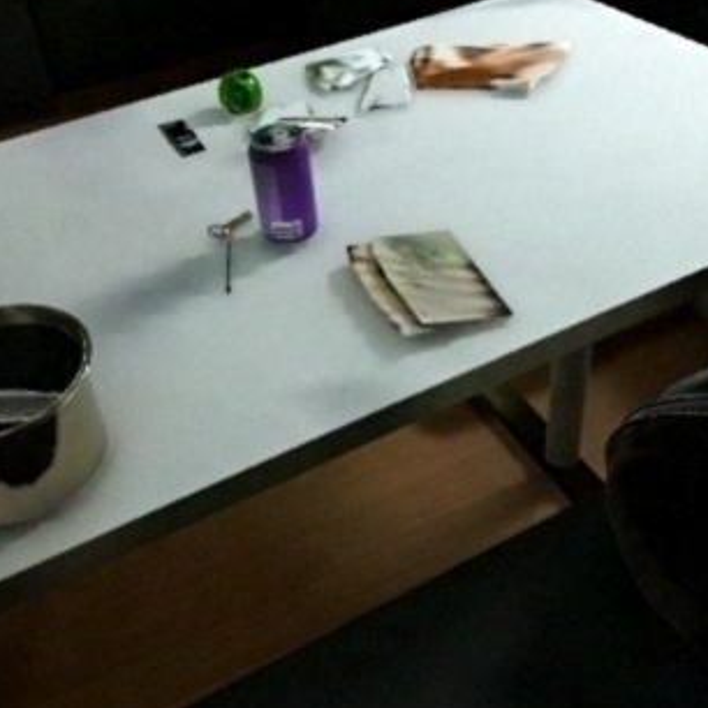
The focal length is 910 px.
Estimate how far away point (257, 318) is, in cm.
91.6
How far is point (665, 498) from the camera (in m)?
0.726
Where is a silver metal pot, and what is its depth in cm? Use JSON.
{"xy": [21, 489], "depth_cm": 70.6}
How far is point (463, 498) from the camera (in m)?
1.657
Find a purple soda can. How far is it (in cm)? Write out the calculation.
Pixel: (274, 158)
Edge pixels: (274, 123), (292, 245)
Span in pixels = √((292 − 274)² + (245 − 123)²) = 123 px
True span ≈ 13.2 cm
Distance = focal length × true span ÷ span in pixels = 910 × 13.2 ÷ 123 = 97.7 cm
